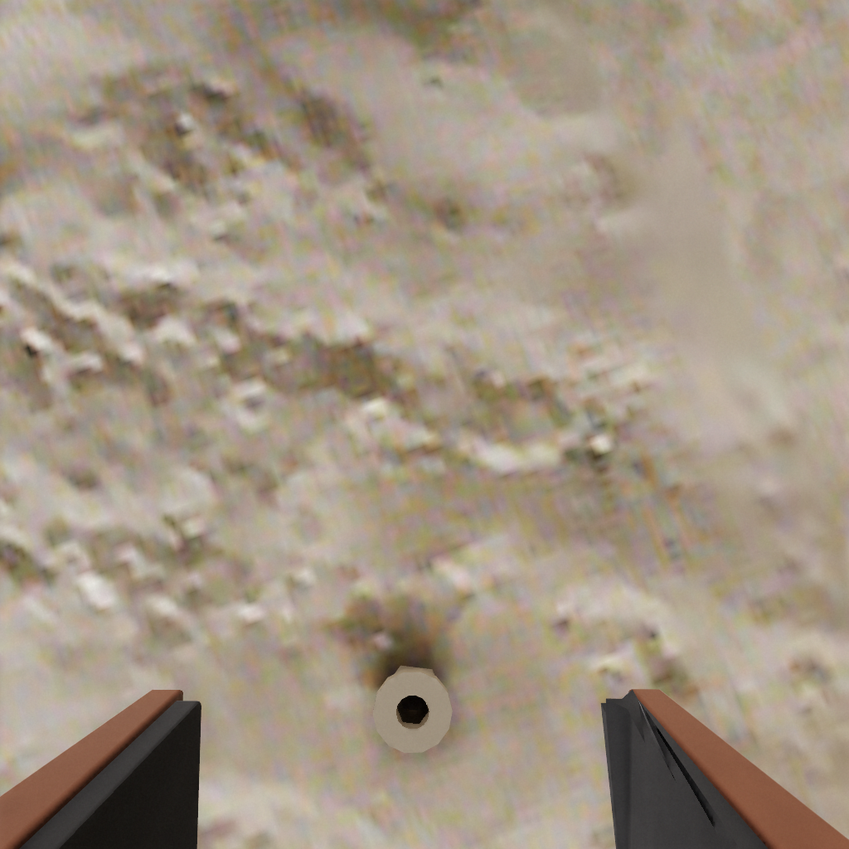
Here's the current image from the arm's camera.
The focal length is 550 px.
[request] Work out where to send the fingers, relative to themselves, to reach the spot at pixel (384, 697).
[reply] 0.5cm left / 0.1cm up / 2.9cm forward.
[request] what sideways move puts the gripper in line with the flanged nut @ (426, 721)?
[reply] 0.3cm right.
[request] tool tip to the spot at pixel (385, 734), distance please
[reply] 2.9cm.
[request] Looking at the image, how far left or right of the fingertips is the spot at pixel (387, 731)?
[reply] 0.4cm left.
